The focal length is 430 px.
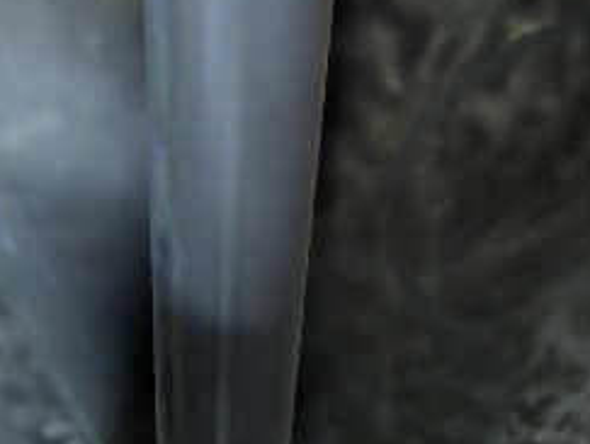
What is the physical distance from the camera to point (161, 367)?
0.066m

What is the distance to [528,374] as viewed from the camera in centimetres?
11.0

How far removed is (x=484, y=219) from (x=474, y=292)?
15 millimetres

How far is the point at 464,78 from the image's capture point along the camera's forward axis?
0.079 m

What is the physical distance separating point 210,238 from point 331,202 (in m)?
0.033

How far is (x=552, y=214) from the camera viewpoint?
0.094 m

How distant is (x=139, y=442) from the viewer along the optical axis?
0.310 feet

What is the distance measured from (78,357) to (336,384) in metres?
0.053

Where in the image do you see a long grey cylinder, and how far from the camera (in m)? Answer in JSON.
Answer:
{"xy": [214, 27], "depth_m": 0.044}

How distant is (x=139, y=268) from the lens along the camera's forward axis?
0.077m

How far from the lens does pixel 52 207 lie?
0.068 metres

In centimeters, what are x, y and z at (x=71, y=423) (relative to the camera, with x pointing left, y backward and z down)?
(4.9, -8.8, 4.3)

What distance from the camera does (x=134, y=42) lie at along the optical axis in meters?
0.061

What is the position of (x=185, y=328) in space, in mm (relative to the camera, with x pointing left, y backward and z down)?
(16, -60, 15)
